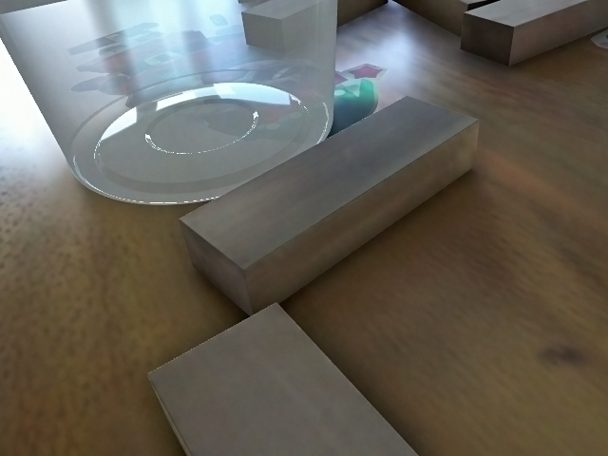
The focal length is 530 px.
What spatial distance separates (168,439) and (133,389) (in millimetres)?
14

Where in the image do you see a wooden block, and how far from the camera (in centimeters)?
[275,233], 10.7 centimeters

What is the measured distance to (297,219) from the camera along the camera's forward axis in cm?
11.0

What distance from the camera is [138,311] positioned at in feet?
0.38

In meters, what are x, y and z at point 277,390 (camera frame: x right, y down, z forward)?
(-0.004, 0.024, 0.078)

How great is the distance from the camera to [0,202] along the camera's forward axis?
0.506ft

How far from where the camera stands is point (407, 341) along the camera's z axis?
10.1cm

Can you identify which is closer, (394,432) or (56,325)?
(394,432)

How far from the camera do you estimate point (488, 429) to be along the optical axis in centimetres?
8.6

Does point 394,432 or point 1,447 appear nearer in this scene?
point 394,432

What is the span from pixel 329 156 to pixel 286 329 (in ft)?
0.18

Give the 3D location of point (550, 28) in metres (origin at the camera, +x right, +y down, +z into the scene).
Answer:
(0.090, -0.073, 0.194)

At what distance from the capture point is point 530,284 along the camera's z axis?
110mm

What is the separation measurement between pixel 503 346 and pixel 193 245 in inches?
2.59

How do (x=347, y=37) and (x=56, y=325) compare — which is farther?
(x=347, y=37)

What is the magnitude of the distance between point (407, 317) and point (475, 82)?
11.3 centimetres

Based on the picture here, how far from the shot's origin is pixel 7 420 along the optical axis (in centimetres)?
9.6

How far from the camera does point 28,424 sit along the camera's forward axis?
9.5 cm
